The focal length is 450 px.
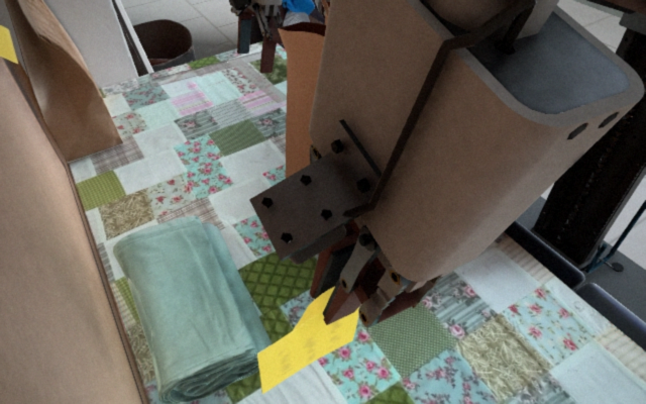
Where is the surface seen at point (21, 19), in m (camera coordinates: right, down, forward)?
(-0.457, -0.276, 0.680)

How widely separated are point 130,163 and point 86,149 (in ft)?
0.298

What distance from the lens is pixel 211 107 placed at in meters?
0.952

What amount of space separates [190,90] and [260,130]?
23.2 centimetres

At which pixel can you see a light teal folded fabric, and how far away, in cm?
[206,286], 55.9 cm

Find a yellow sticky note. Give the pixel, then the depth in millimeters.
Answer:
(285, 351), 285 millimeters

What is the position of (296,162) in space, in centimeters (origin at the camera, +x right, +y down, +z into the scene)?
(-3.6, -5.4, 60.8)

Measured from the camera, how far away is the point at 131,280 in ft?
1.906

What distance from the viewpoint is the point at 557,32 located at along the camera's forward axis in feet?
0.372

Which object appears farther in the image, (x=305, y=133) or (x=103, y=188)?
(x=103, y=188)

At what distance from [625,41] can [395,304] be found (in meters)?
0.827

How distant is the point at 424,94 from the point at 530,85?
0.077ft

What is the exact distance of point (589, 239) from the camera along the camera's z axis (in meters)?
1.012

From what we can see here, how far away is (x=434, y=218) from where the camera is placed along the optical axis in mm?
128

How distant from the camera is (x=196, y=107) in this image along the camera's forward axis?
954mm

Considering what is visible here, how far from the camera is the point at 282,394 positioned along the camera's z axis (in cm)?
52.9

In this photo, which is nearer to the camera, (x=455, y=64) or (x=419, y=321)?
(x=455, y=64)

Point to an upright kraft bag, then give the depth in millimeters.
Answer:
[92,130], 831 millimeters

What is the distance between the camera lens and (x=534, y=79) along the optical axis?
100 mm

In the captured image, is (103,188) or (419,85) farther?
(103,188)
